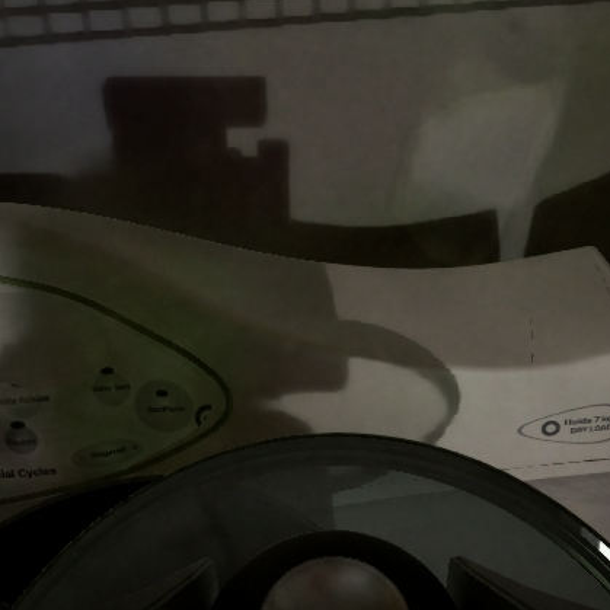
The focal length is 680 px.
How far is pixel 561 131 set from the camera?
67.7cm

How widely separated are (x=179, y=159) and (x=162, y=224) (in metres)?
0.073

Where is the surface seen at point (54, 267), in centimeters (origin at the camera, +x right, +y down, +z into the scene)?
(-13.1, -2.0, 35.8)

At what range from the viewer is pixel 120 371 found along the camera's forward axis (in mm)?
369

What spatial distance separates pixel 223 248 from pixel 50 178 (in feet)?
0.927

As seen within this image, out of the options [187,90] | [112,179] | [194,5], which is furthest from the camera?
[112,179]

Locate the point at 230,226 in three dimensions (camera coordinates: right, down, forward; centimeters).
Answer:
(-7.5, -8.0, 68.8)

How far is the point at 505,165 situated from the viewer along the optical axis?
69.1 cm

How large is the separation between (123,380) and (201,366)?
0.043m

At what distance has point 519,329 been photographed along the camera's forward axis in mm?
417

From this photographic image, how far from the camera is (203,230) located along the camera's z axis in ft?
2.252

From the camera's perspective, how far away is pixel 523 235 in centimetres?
75.0

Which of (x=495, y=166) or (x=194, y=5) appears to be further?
(x=495, y=166)

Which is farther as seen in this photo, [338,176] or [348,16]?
[338,176]

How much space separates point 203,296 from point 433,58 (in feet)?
1.210

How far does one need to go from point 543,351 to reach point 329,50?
340 millimetres

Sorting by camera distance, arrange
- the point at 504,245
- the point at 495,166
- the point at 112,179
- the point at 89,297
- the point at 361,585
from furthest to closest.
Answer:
the point at 504,245 > the point at 495,166 > the point at 112,179 > the point at 89,297 > the point at 361,585

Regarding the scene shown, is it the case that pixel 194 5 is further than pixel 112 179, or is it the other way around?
pixel 112 179

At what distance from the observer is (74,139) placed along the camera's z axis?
609 mm

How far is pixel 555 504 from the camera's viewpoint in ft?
0.685

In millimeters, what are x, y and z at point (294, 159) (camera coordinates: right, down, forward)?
(-10, -141, 653)

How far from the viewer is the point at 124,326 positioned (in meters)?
0.366

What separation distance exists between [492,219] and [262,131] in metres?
0.272
